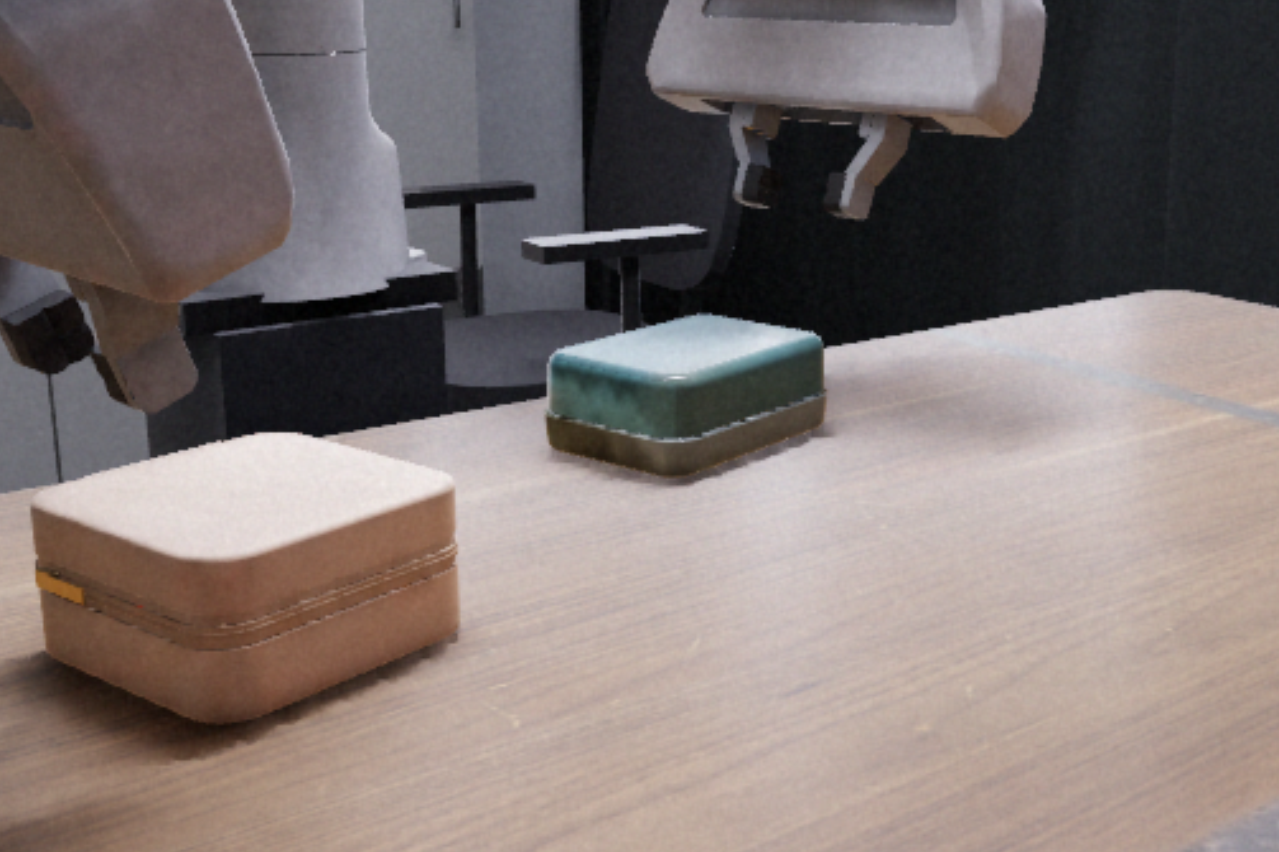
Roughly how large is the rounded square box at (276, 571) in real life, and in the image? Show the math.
Real size ≈ 12.3 cm
Endpoints: (43, 618), (457, 535)
Size in pixels = √((457 - 43)² + (618 - 535)²) = 422 px
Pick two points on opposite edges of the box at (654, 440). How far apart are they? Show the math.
Real size ≈ 11.7 cm
Endpoints: (554, 448), (815, 429)
Size in pixels = √((815 - 554)² + (448 - 429)²) = 262 px
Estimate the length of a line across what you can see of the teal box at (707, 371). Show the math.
Real size ≈ 12.5 cm
Endpoints: (550, 411), (823, 343)
Size in pixels = √((823 - 550)² + (411 - 343)²) = 281 px
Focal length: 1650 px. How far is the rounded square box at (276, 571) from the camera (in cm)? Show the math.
Distance = focal length · real size / size in pixels = 1650 · 12.3 / 422 = 48.1 cm
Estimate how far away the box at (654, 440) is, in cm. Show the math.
Distance = focal length · real size / size in pixels = 1650 · 11.7 / 262 = 73.7 cm
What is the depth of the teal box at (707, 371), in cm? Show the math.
Distance = focal length · real size / size in pixels = 1650 · 12.5 / 281 = 73.4 cm
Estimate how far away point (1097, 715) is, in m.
0.467
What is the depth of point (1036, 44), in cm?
73.0
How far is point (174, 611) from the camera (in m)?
0.450
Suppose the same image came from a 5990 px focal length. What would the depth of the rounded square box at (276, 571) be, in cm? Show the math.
Distance = focal length · real size / size in pixels = 5990 · 12.3 / 422 = 174.6 cm
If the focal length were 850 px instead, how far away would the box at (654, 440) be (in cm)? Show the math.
Distance = focal length · real size / size in pixels = 850 · 11.7 / 262 = 38.0 cm
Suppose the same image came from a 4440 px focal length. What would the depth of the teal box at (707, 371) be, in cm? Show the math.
Distance = focal length · real size / size in pixels = 4440 · 12.5 / 281 = 197.5 cm
